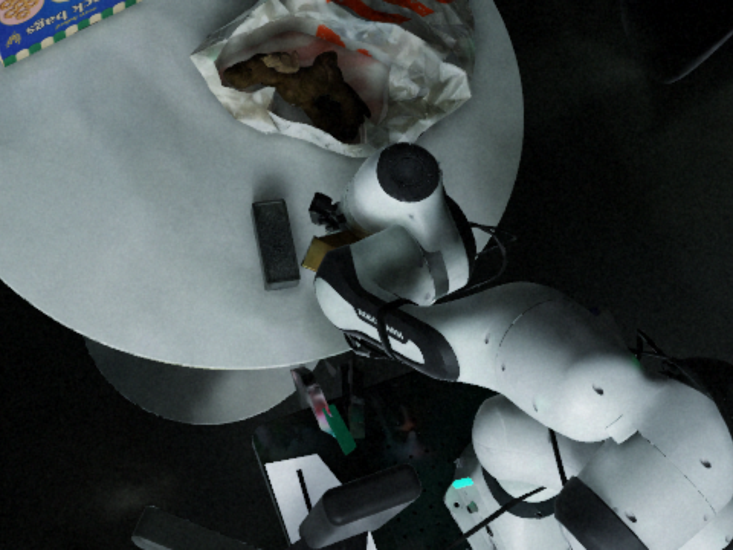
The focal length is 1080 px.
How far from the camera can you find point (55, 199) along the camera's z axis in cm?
152.3

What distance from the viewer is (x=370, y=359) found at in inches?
104.44

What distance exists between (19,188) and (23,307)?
1.11 m

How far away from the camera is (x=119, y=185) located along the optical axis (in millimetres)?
1546

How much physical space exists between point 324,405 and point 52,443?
1157mm

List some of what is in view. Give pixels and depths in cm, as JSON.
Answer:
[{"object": "dark grey rectangular block", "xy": [280, 272], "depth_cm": 150.6}, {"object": "brown toy", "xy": [326, 95], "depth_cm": 162.2}]

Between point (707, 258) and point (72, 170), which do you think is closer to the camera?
point (72, 170)

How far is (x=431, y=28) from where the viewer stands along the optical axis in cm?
165.3

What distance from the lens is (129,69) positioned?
1.61 meters

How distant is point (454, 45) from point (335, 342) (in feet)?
1.66

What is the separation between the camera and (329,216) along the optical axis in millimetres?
1435

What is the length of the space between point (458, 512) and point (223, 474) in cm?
108.4

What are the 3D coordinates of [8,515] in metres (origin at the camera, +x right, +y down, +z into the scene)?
(-0.788, 0.529, 2.399)

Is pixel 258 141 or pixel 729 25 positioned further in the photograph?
pixel 729 25

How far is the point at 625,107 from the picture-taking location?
3031mm

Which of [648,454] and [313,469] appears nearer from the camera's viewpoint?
[648,454]

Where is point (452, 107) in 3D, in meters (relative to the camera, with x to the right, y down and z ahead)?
(0.134, -0.259, 1.660)

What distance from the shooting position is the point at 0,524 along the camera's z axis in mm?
2390
